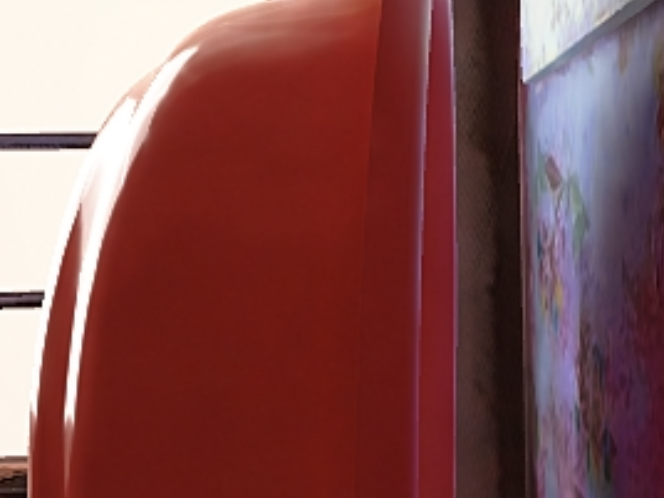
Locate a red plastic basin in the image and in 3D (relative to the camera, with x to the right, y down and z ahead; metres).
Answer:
(313,464), at (-0.004, 0.048, 0.205)

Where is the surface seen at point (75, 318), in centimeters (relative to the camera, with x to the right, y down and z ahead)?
(-6.9, 1.8, 24.6)

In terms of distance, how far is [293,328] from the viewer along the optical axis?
211 millimetres

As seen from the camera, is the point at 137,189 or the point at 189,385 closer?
the point at 189,385

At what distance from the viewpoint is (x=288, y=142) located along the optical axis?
23.1 cm

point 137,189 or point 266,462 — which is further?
point 137,189

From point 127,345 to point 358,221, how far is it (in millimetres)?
67

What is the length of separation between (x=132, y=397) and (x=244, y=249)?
4.5 cm

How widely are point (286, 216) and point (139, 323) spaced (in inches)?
1.80

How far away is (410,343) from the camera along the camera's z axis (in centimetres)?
18.5

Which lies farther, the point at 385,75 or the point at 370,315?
the point at 385,75

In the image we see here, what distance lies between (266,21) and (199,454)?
0.138m

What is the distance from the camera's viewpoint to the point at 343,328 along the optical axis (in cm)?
20.6

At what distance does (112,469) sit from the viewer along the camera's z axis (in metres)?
0.226

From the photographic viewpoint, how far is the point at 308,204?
0.720 feet

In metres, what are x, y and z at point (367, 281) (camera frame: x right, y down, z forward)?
(0.007, 0.006, 0.183)

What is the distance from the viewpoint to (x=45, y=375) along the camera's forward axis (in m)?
0.251

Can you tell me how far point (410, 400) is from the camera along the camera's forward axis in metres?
0.184
